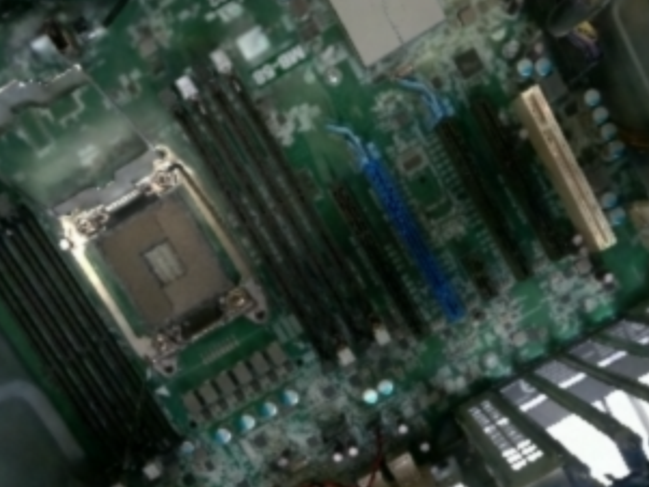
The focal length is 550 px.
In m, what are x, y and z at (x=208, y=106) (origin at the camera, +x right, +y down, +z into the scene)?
(-0.056, -0.063, 0.293)

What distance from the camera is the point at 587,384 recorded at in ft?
0.93

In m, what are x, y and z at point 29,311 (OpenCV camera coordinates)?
(-0.152, 0.039, 0.296)

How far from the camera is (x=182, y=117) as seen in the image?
29.2 centimetres

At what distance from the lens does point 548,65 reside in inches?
11.03

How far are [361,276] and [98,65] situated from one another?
166mm

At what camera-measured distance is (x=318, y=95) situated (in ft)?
0.97

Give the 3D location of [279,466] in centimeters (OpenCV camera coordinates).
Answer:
(-2.4, 12.3, 28.7)

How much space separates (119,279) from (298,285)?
9.2cm

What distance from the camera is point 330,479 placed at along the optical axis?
28.5 centimetres

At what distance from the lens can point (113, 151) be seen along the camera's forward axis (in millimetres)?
298

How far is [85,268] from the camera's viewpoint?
294 mm

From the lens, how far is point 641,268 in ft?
0.93

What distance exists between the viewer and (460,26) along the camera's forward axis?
29.3cm
